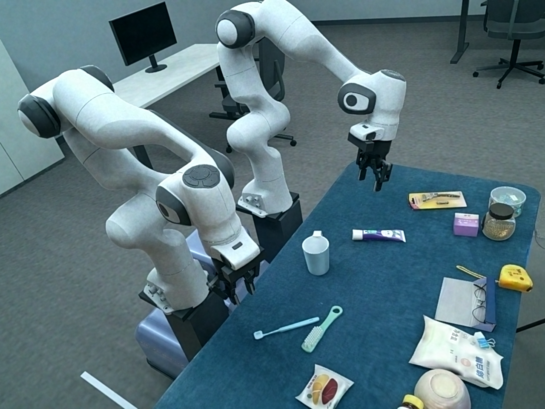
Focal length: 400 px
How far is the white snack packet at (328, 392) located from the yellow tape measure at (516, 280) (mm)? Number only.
587
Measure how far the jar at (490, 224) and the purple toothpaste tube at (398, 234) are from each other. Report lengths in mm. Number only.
269
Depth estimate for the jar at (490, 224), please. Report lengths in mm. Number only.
1198
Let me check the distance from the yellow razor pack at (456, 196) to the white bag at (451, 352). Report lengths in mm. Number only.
652
